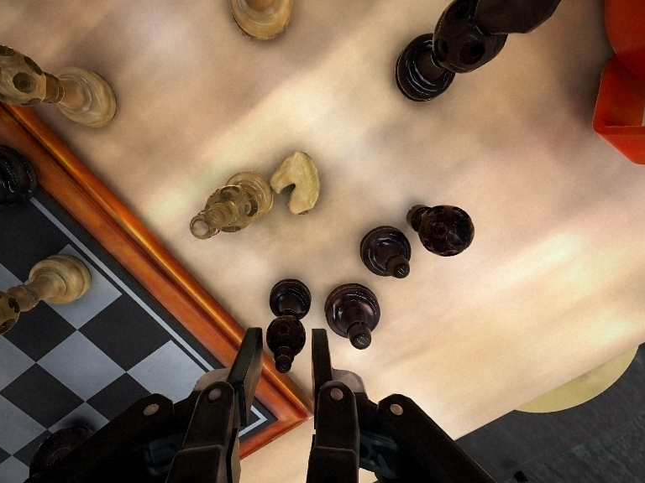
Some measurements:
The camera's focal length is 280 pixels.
The black pawn @ [356, 303] — depth?
a: 17.8 centimetres
b: 10.0 centimetres
c: 5.6 centimetres
d: 31.7 centimetres
-> a
Point [35, 166] — depth?
a: 25.3 centimetres
b: 4.3 centimetres
c: 14.0 centimetres
d: 7.8 centimetres
-> c
Is point [522, 147] less than 30 centimetres out from the lens?
a: Yes
b: No
-> a
What is the distance between the camera and point [177, 257]?
a: 3.7 centimetres
b: 8.1 centimetres
c: 17.7 centimetres
-> c
Estimate how far from the lens point [374, 111] is.
a: 15.9 centimetres
b: 8.0 centimetres
-> a
i need the depth for point [501, 279]
a: 4.7 centimetres
b: 19.3 centimetres
c: 9.5 centimetres
-> b
Quick check: how far is the black pawn @ [356, 303] from point [522, 147]?
a: 13.4 centimetres
b: 27.8 centimetres
-> a
What's the depth of point [133, 218] in this frame?
a: 25.3 centimetres
b: 16.5 centimetres
-> b
